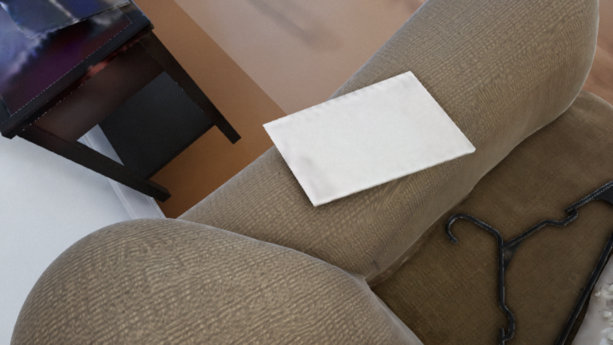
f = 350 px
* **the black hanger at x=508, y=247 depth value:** 59.6 centimetres
